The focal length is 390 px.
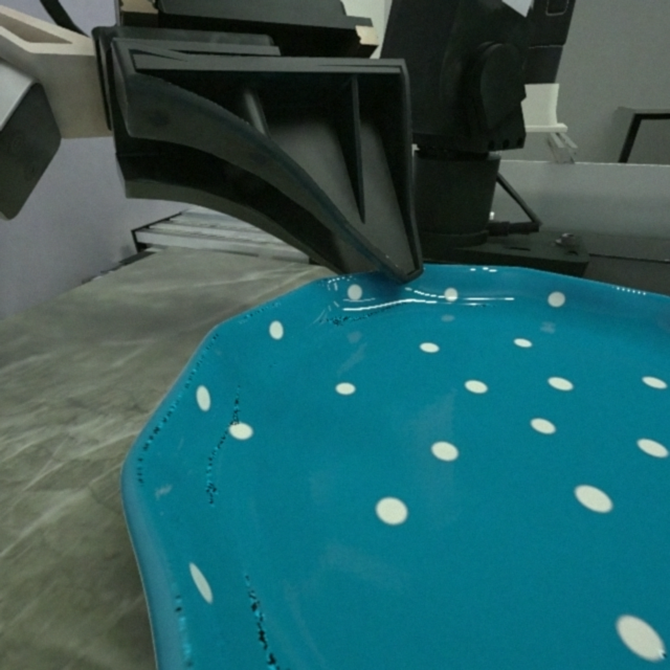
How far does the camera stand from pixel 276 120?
14.3 centimetres

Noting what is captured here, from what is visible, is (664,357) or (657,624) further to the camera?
(664,357)

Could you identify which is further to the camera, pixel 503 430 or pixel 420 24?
pixel 420 24

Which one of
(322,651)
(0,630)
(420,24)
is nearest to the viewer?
(322,651)

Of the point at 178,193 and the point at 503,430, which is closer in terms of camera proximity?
the point at 503,430

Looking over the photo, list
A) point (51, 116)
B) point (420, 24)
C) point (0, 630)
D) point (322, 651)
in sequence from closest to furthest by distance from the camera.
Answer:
point (322, 651) < point (0, 630) < point (51, 116) < point (420, 24)

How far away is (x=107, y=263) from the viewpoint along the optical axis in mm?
392

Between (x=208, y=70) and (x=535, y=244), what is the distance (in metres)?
0.257

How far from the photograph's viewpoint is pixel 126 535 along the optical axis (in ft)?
0.395

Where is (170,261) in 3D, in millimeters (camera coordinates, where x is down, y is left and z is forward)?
(-61, 136, 322)

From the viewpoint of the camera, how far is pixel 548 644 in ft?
0.205

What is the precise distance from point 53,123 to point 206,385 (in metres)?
0.125

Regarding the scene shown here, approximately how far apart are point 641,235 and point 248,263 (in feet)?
1.112

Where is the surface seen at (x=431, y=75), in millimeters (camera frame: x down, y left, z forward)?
(-148, -55, 222)

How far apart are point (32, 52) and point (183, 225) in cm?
29.6

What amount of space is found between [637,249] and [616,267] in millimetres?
45

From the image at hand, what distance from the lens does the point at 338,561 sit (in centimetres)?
7.4

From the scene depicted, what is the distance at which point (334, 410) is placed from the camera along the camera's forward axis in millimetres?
114

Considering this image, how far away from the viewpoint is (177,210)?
1.520ft

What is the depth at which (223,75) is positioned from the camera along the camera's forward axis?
0.116 m

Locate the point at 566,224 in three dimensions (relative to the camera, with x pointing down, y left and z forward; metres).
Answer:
(-0.105, -0.220, 0.371)

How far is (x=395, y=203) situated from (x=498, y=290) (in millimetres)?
63

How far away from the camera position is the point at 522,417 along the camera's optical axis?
112mm
